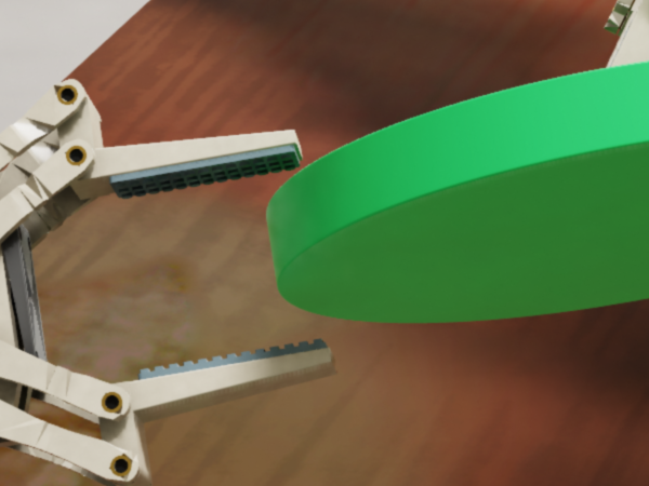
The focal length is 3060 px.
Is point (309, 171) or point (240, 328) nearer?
point (309, 171)

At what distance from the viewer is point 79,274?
1232 mm

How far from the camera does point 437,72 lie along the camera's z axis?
1387 millimetres

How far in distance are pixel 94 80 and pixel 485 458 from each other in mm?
332

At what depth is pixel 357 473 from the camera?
111.8cm

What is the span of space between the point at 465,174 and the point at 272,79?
59.3 centimetres

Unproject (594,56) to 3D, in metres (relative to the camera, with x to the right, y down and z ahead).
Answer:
(0.124, -0.086, 1.404)

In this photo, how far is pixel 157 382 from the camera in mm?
870

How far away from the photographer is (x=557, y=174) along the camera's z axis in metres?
0.797

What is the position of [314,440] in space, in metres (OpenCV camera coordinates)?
(-0.004, 0.073, 1.136)

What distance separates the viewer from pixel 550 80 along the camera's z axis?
0.786m

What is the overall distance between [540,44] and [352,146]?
1.997 feet

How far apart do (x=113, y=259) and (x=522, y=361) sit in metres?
0.177

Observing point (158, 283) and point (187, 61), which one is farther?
point (187, 61)

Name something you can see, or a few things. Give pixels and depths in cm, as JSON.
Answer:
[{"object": "green round plate", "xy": [636, 162], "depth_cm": 79.8}]

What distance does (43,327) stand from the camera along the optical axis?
1.198 meters

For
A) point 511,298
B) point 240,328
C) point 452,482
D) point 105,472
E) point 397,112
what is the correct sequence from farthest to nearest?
point 397,112 > point 240,328 > point 452,482 > point 511,298 > point 105,472

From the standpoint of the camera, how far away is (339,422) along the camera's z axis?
1.146 meters
